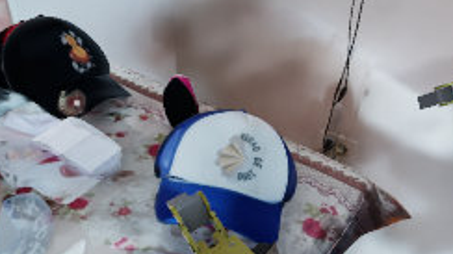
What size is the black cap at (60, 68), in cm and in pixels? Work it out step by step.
Physical span ≈ 17.9 cm
Edges: (21, 94), (98, 45)
Apparent span = sqrt((98 - 21)^2 + (94 - 45)^2) = 91 px
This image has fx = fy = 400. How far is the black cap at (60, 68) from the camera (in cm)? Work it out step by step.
Distance from the camera = focal length * physical span / apparent span = 400 * 17.9 / 91 = 78.7 cm
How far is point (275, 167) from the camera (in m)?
0.574
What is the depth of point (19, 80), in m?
0.763
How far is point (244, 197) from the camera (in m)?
0.534
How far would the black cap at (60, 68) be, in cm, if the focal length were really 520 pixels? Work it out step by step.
Distance from the camera = focal length * physical span / apparent span = 520 * 17.9 / 91 = 102.3 cm
